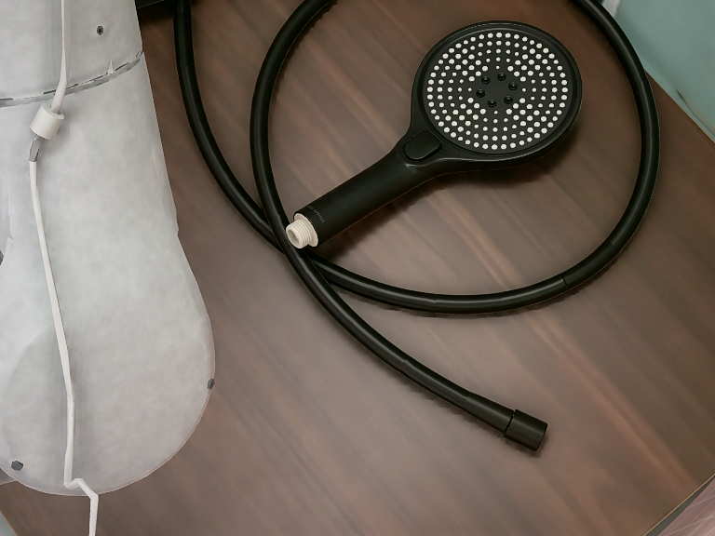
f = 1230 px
The estimated depth of the hose connector at (x=532, y=435) from the camera is 86.1 cm.
The camera is separated from the black shower hose at (x=469, y=401) by 86.8 cm.
The nearer to the camera, of the spot at pixel (x=21, y=241) and the spot at pixel (x=213, y=5), is the spot at pixel (x=21, y=241).
From where the picture was taken, the spot at pixel (x=231, y=518) is about 86.0 cm away.
From the black shower hose at (x=469, y=401) to the hose connector at (x=532, y=435) it is 4.9 cm.
The Euclidean distance from the spot at pixel (x=612, y=231) to the spot at pixel (x=10, y=306) measures 57.1 cm.
